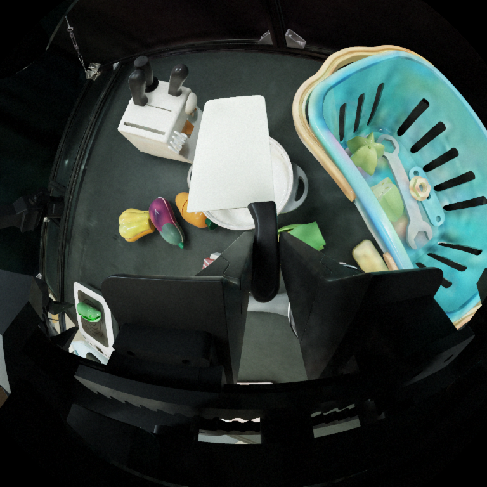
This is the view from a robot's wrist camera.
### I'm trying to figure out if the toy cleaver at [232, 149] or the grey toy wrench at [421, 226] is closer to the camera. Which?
the toy cleaver

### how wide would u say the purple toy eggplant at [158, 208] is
3.1 cm

